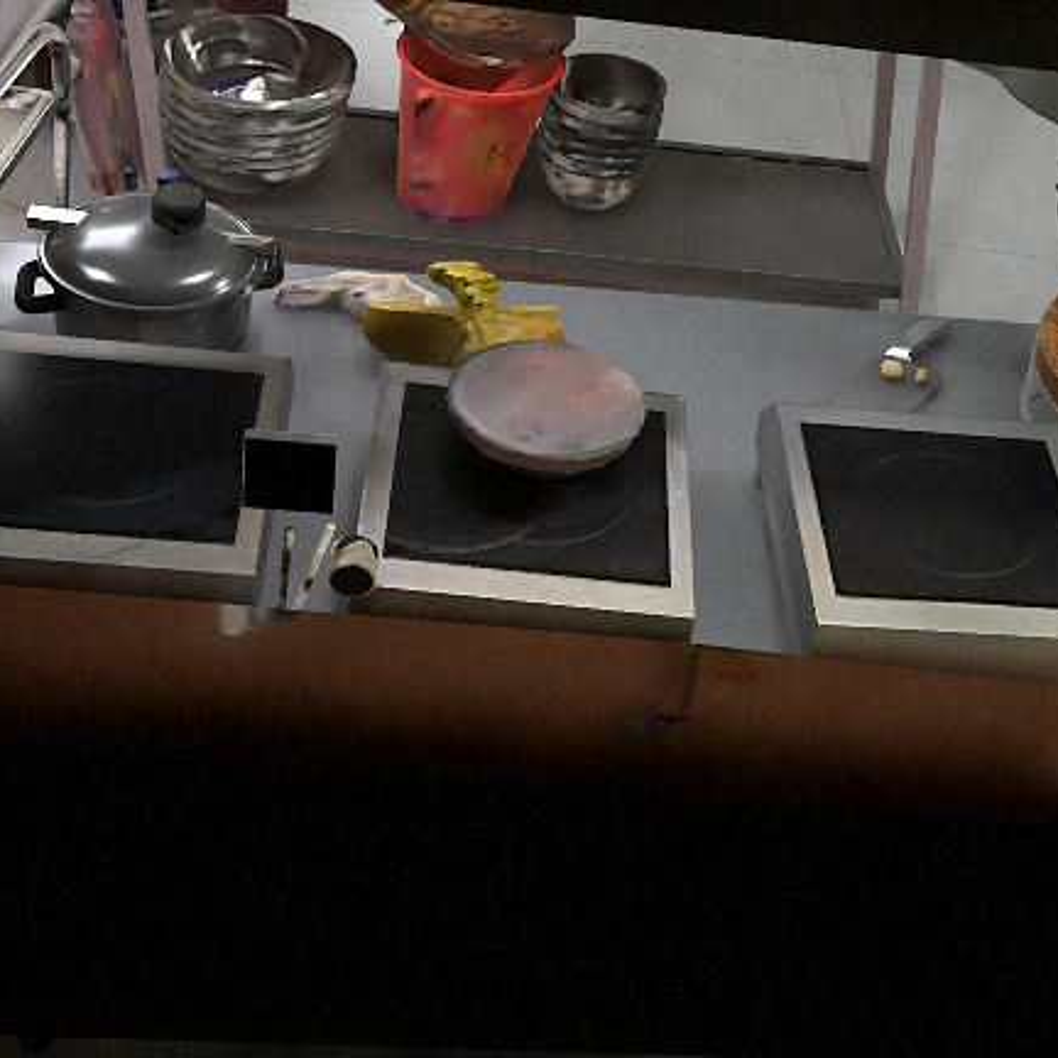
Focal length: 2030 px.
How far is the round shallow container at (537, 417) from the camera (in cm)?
223.5
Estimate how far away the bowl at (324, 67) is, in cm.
388.3
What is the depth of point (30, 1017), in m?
2.453
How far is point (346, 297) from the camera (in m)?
2.612
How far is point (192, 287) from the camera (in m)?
2.377
